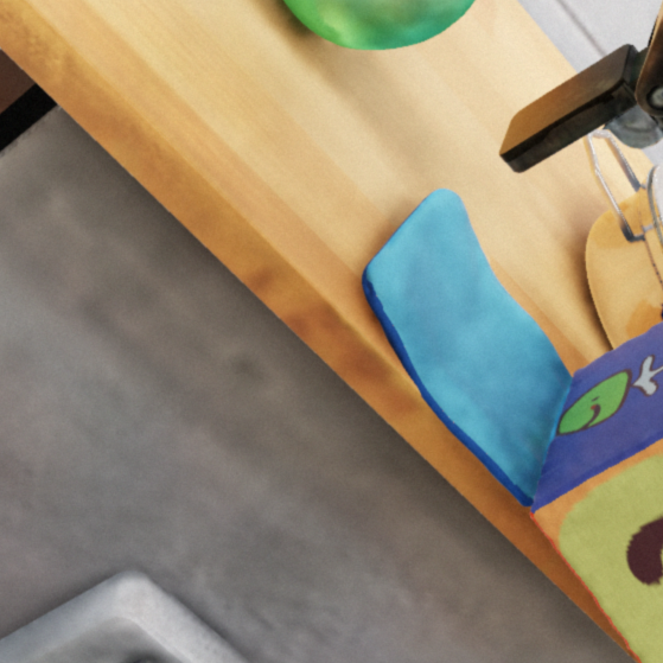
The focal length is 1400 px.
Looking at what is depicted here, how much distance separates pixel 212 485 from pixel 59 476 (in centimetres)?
4.1

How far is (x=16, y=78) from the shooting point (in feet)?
0.994

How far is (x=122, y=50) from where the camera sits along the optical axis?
0.289 metres

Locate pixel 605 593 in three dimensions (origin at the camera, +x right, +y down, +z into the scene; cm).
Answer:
(6.1, 5.9, 31.2)

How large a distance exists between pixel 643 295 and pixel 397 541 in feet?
0.348

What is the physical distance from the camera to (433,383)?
31.7 cm

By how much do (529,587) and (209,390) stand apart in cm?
9.8

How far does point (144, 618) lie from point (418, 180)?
0.451 feet

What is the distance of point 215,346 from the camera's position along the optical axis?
334 millimetres

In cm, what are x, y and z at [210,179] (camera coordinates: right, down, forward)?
(-2.5, -3.1, 29.0)

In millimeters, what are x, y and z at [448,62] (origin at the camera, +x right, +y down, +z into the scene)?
(36, -83, 430)

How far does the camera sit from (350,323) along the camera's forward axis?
306mm

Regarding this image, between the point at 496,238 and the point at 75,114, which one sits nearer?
the point at 75,114

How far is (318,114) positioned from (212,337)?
61 millimetres

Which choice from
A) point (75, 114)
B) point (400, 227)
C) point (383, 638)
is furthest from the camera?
point (383, 638)

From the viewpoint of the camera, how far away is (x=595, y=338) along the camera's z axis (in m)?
0.411

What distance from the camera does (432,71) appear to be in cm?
41.6

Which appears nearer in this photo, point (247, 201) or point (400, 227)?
point (247, 201)

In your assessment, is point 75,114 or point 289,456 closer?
point 75,114

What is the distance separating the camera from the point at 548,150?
33.6cm

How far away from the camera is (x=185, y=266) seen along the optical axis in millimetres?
322

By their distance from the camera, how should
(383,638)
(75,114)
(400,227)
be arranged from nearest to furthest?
(75,114), (400,227), (383,638)

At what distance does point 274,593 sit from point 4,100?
0.499ft
